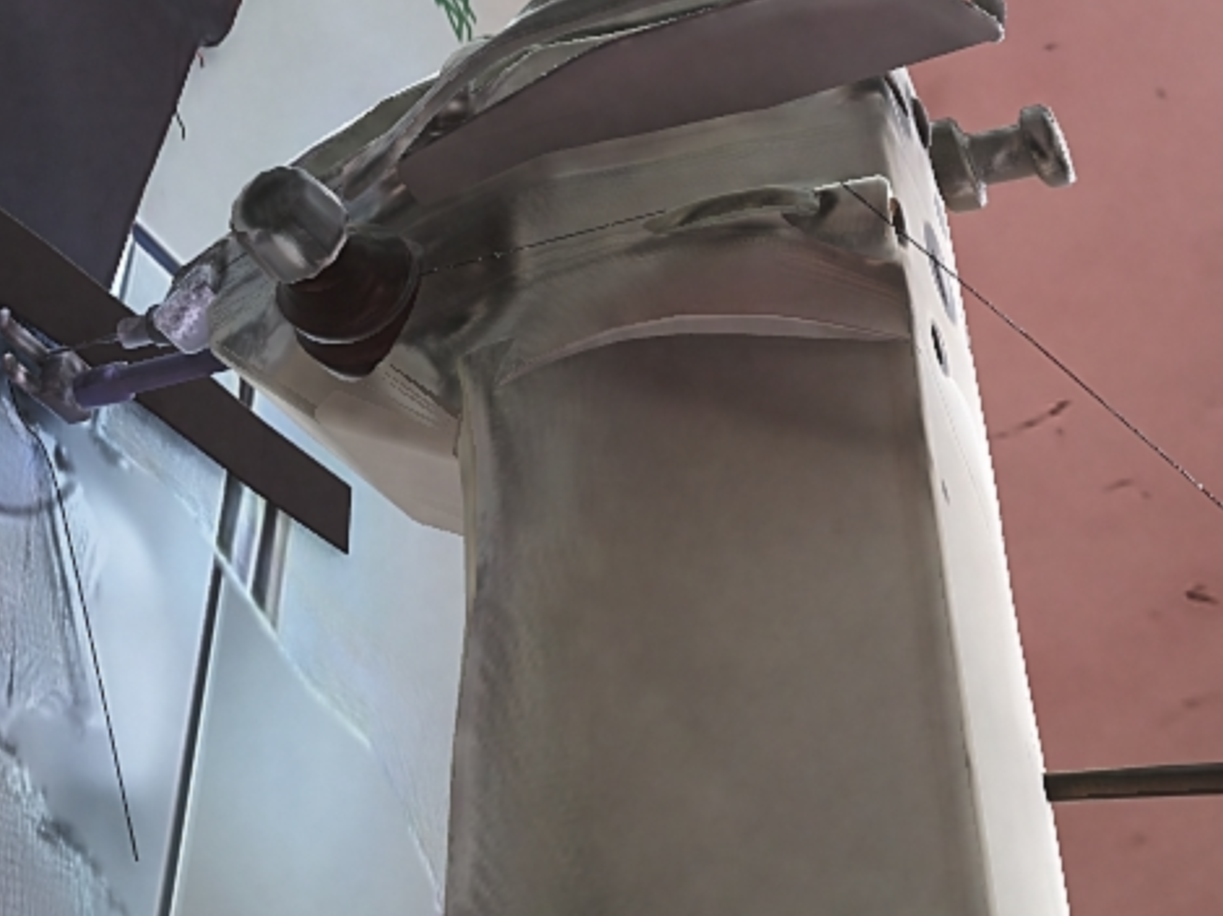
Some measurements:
Distance of the machine tension knob near <287, 225> from the lens, in inches? A rough figure will do. 10 inches
narrower than 0.3 inches, the machine tension knob near <287, 225>? Reply YES or NO. NO
